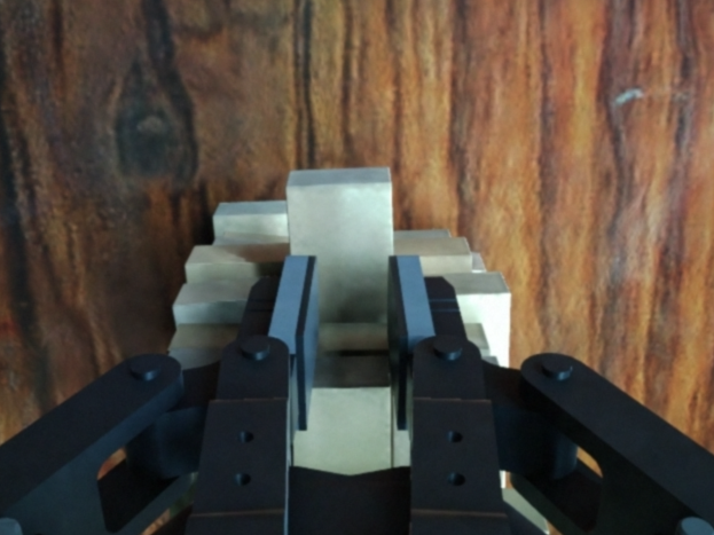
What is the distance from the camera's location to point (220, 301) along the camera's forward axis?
0.206 metres

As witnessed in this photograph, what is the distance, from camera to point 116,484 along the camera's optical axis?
5.88 inches

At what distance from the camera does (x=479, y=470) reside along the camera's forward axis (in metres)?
0.116

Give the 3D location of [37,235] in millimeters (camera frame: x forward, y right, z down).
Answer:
(278, -105, -11)

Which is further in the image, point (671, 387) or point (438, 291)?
point (671, 387)

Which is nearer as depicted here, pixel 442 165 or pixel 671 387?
pixel 442 165

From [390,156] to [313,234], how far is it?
78 millimetres

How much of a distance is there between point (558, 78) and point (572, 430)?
15.4 cm

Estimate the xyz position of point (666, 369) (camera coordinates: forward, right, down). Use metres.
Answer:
(0.297, 0.108, 0.036)

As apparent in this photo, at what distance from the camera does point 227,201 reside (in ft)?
0.901

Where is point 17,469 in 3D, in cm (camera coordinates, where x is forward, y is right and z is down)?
(12.4, -4.9, 2.9)

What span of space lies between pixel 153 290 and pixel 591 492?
179 mm

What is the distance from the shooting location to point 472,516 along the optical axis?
10.5 centimetres

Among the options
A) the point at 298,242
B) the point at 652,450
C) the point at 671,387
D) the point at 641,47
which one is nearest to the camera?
the point at 652,450

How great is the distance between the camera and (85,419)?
5.27 inches

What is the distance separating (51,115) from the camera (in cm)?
26.4

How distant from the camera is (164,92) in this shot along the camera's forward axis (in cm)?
26.2

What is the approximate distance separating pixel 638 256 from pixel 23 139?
203mm

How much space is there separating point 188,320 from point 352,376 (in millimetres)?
47

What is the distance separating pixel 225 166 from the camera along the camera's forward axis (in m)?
0.270

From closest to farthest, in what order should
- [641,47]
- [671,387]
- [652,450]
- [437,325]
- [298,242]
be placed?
1. [652,450]
2. [437,325]
3. [298,242]
4. [641,47]
5. [671,387]

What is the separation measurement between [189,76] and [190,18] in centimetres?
1.7

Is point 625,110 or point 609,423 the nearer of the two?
point 609,423
